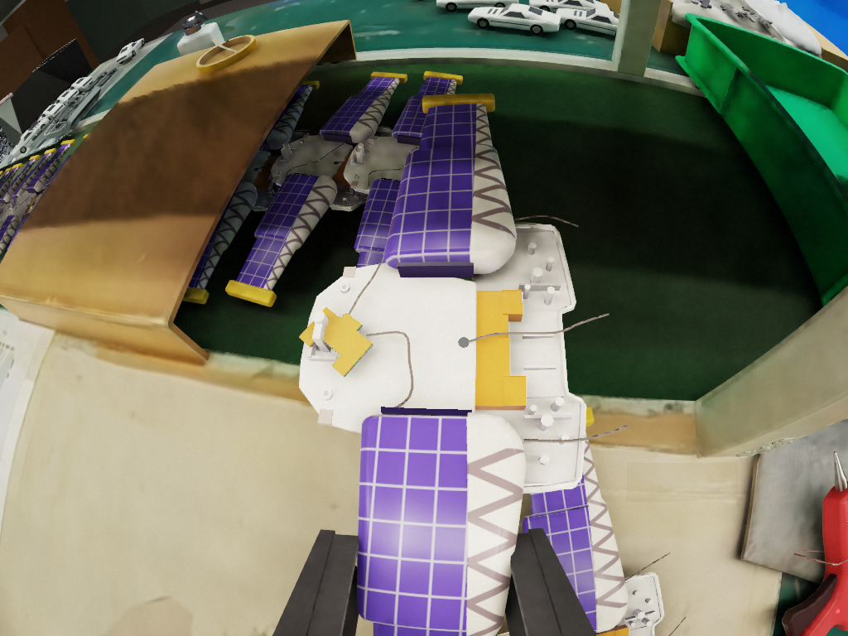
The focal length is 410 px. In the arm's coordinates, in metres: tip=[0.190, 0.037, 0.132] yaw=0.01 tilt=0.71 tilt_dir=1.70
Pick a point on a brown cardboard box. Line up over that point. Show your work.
Brown cardboard box: pixel (92, 278)
Where the gripper would land: (446, 539)
Error right in the image ≈ -0.275 m
Error up in the image ≈ 0.160 m
Image right, in the arm's axes = (cos(yaw), sin(yaw)) = (cos(0.01), sin(0.01)) = (1.000, 0.010)
Image up, in the arm's axes = (-sin(yaw), cos(yaw)) = (-0.010, 1.000)
Move = error right × image right + error up × image up = -0.275 × (1.000, 0.010) + 0.160 × (-0.010, 1.000) = (-0.277, 0.157) m
Target = tip + move = (0.190, 0.037) + (-0.277, 0.157) = (-0.087, 0.194) m
Distance to move = √((-0.277)² + 0.157²) = 0.318 m
Lined up to begin with (within 0.02 m)? 0.318 ≥ 0.02, so no
